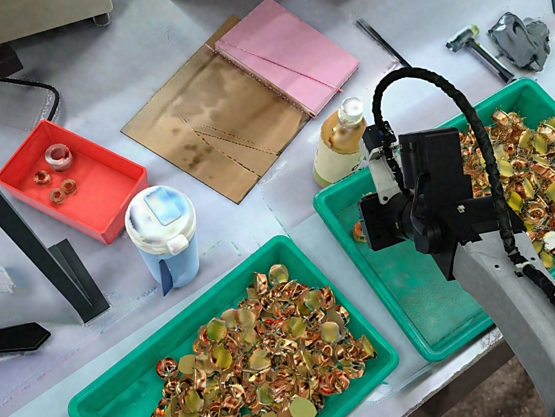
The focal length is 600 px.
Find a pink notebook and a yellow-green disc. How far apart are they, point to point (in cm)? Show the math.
Pink notebook: pixel (312, 71), depth ~ 103.1 cm
Yellow-green disc: pixel (193, 405), depth ~ 77.6 cm
Gap across the image ~ 52.5 cm
Depth gap = 103.1 - 77.6 = 25.5 cm
Total distance = sqrt(gap across the image**2 + depth gap**2) = sqrt(52.5**2 + 25.5**2) = 58.4 cm
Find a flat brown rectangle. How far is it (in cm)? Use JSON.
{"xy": [193, 118], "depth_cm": 100.2}
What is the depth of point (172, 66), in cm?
104.8
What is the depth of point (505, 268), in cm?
50.3
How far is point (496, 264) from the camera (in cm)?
50.8
